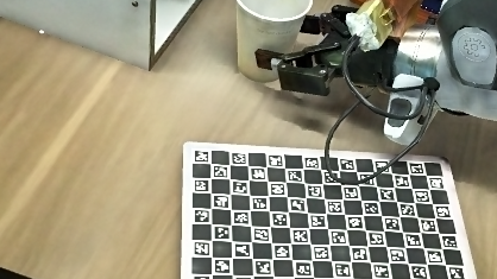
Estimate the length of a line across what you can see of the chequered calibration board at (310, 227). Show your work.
True size ≈ 29.8 cm
Opposite edges: (182, 222), (465, 234)
Size in the image = √((465 − 182)² + (234 − 222)²) = 283 px
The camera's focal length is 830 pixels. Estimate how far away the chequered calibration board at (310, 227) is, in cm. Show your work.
Depth = focal length × true size / size in the image = 830 × 29.8 / 283 = 87.4 cm
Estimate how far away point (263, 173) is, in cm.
88.3
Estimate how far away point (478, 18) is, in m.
0.746
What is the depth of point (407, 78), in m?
0.860
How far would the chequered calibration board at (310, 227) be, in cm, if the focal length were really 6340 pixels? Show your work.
Depth = focal length × true size / size in the image = 6340 × 29.8 / 283 = 667.6 cm
